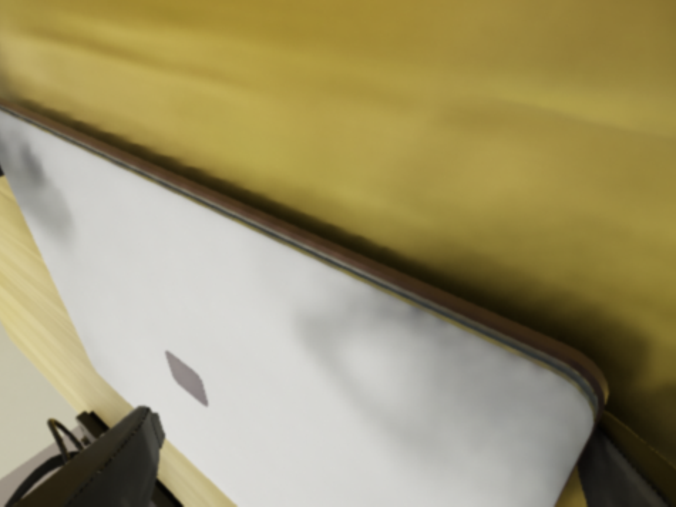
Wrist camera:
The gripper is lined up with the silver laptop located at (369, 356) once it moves 0.0 cm to the right and 0.4 cm up.
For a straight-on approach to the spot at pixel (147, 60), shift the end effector 7.4 cm to the left and 6.3 cm up.
